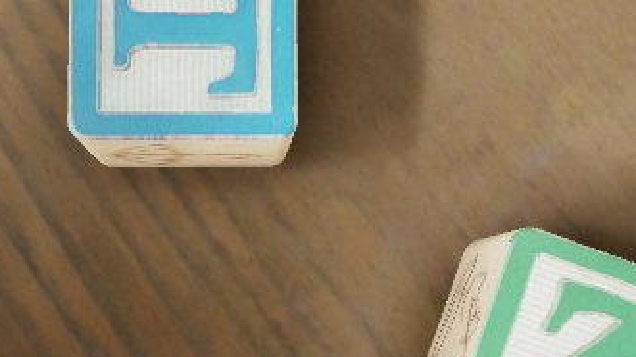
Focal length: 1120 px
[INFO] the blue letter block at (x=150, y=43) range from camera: 15 cm.
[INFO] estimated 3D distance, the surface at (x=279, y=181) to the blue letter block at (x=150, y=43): 4 cm.
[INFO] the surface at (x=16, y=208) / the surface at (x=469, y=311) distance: 7 cm.
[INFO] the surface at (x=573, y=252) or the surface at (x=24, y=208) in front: The surface at (x=573, y=252).
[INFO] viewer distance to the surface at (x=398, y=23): 18 cm.
